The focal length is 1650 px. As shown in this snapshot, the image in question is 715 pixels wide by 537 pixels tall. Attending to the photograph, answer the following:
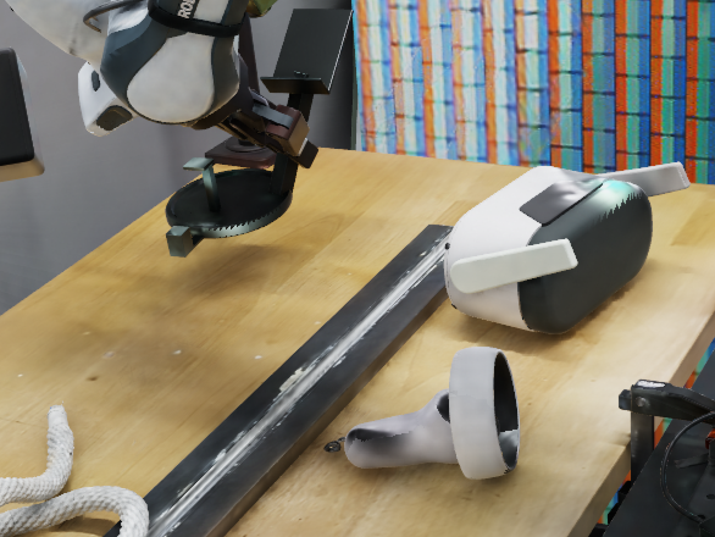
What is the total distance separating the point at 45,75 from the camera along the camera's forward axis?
1.701m

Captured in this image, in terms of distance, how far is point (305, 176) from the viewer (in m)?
1.724

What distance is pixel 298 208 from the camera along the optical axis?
5.405ft

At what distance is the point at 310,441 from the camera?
1228mm

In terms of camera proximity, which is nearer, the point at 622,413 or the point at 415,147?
the point at 622,413

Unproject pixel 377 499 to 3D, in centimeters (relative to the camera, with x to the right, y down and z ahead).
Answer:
(1.4, 16.2, 115.7)

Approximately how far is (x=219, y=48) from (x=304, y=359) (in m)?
0.290

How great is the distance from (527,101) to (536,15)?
0.105m

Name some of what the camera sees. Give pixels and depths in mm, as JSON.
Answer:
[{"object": "hand controller", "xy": [476, 385], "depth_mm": 1118}, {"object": "headset", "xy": [576, 234], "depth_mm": 1320}]

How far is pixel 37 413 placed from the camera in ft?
4.315

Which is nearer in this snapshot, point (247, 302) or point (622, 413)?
point (622, 413)

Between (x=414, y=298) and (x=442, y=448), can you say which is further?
(x=414, y=298)

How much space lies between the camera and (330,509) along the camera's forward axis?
3.777ft

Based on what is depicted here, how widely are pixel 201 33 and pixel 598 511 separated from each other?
429 millimetres

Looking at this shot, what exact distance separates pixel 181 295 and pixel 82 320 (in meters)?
0.092

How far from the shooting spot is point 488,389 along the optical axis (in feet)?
3.661

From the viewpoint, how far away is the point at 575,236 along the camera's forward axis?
4.326 feet

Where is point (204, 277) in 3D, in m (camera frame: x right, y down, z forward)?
(-0.141, 0.008, 1.520)
